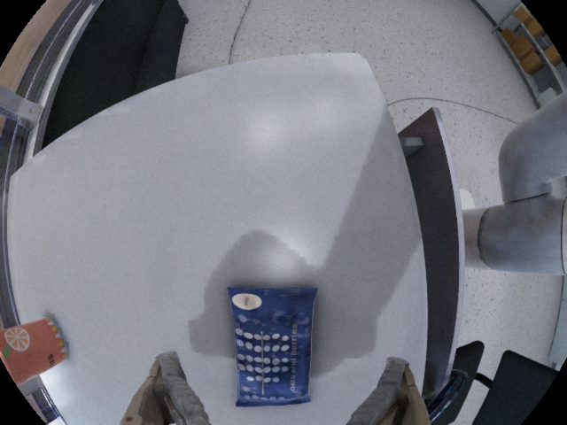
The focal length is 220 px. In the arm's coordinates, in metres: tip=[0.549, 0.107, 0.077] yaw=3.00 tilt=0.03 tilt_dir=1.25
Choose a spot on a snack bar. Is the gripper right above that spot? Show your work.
Snack bar: at (261, 366)
Where the gripper would land: (282, 359)
Gap right in the picture ~ -0.016 m
Gap up in the picture ~ -0.008 m
Picture right, in the arm's axes = (cos(yaw), sin(yaw)) = (cos(3.00), sin(3.00)) = (-0.990, 0.141)
Picture up, in the arm's axes = (-sin(yaw), cos(yaw)) = (-0.141, -0.990)
Move = gap right * picture right + gap up * picture up = -0.016 * (-0.990, 0.141) + (-0.008) * (-0.141, -0.990) = (0.017, 0.006) m
New position = tip + move = (0.549, 0.107) + (0.017, 0.006) = (0.566, 0.113) m
Length of the move = sqrt(0.017**2 + 0.006**2) = 0.018 m
Lined up (within 0.02 m)? 0.018 < 0.02, so yes
